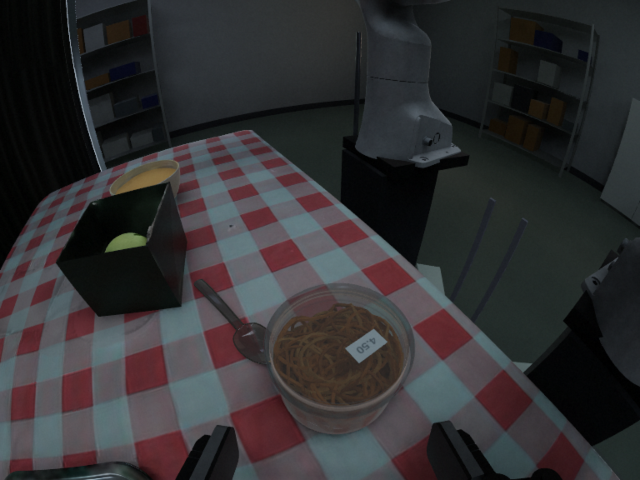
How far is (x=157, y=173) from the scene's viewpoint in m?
0.390

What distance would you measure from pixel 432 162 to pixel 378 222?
0.148 metres

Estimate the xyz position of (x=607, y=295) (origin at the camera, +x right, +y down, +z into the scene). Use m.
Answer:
(0.294, 0.057, 0.177)

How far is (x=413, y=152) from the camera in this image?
1.473 ft

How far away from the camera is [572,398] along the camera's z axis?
0.622 feet

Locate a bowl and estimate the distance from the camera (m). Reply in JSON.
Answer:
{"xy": [174, 185], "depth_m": 0.363}

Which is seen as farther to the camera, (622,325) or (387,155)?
(387,155)

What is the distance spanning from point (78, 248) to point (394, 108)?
0.475 meters

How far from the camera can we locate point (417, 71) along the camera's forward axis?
1.242 feet

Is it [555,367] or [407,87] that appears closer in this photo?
[555,367]

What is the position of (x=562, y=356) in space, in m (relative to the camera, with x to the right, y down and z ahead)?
(0.261, 0.125, 0.208)

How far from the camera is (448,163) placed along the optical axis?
487 millimetres

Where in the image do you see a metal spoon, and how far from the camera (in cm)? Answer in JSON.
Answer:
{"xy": [242, 342], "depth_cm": 21.5}

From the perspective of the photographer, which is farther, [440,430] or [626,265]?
[626,265]

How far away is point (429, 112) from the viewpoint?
432mm

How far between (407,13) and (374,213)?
1.250 feet

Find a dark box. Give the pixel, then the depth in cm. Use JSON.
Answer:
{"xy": [90, 265], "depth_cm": 18.4}

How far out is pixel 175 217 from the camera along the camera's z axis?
28.1 cm

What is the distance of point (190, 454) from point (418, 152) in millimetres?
504

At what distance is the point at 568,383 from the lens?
7.76 inches
